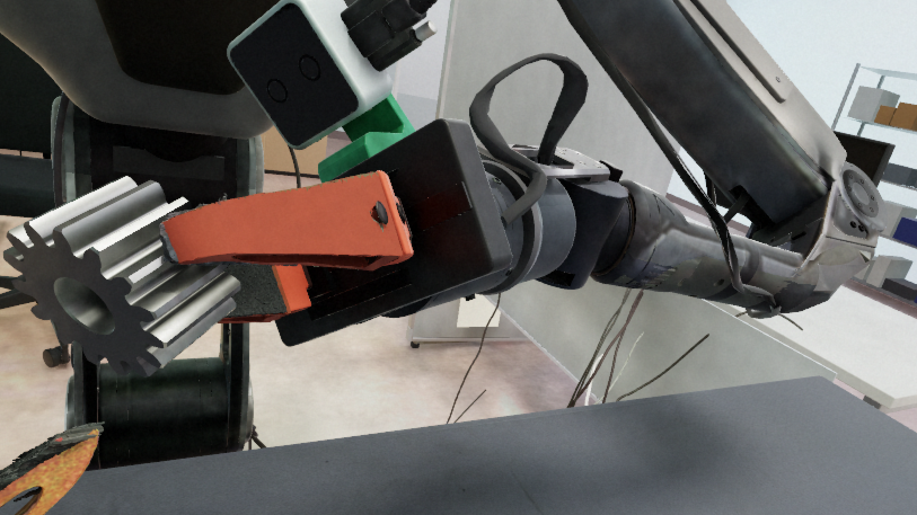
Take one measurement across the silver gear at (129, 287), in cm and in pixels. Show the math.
Real span ~ 4.1 cm
Edges: (73, 199), (174, 358)
Apparent span = sqrt((174 - 73)**2 + (358 - 199)**2) = 188 px
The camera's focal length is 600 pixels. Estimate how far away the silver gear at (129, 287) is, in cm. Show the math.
Depth = focal length * real span / apparent span = 600 * 4.1 / 188 = 13.1 cm
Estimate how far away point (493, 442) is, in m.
0.54
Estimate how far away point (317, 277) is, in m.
0.22
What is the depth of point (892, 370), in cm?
137.6
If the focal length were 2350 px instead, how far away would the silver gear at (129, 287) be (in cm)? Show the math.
Depth = focal length * real span / apparent span = 2350 * 4.1 / 188 = 51.2 cm
